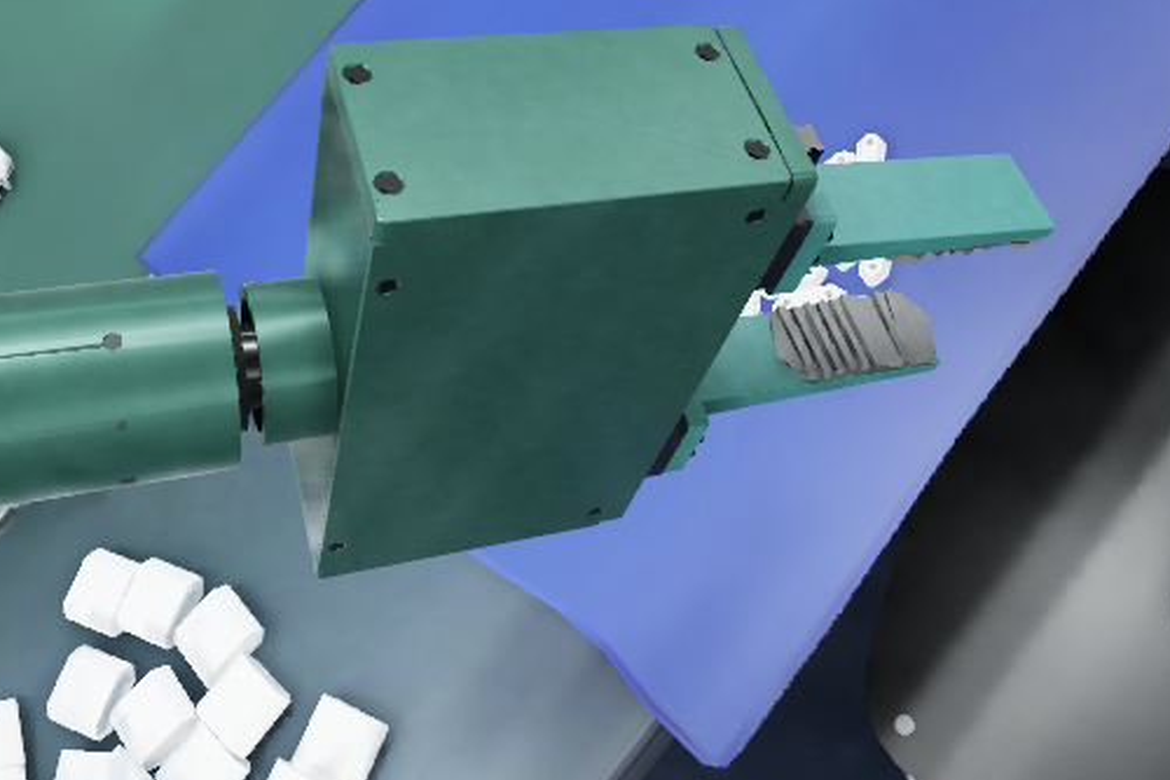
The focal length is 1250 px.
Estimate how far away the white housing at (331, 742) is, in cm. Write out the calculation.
Physical size ≈ 3.3 cm
Edges: (306, 730), (372, 763)
Size in pixels = √((372 − 306)² + (763 − 730)²) = 74 px
Distance from the camera = focal length × physical size / size in pixels = 1250 × 3.3 / 74 = 55.7 cm
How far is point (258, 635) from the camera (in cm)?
57.8
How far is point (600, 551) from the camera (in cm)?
53.9
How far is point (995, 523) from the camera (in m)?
0.835
